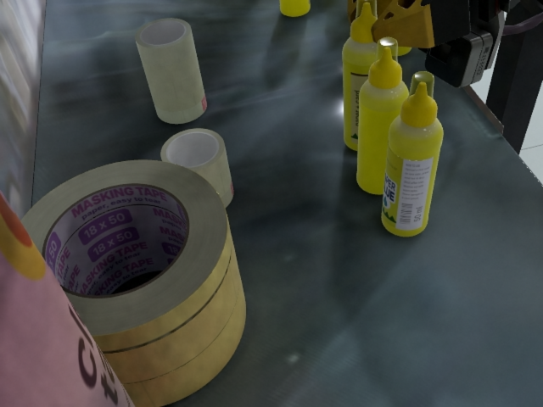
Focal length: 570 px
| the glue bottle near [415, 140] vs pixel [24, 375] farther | the glue bottle near [415, 140] |
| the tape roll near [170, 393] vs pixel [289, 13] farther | pixel [289, 13] |
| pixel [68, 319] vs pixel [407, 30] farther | pixel [407, 30] |
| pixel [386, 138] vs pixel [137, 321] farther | pixel [386, 138] |
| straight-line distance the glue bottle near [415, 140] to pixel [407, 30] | 3 inches |
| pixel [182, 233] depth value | 14 inches |
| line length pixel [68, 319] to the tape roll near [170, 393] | 7 inches |
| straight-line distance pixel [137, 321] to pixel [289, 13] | 17 inches |
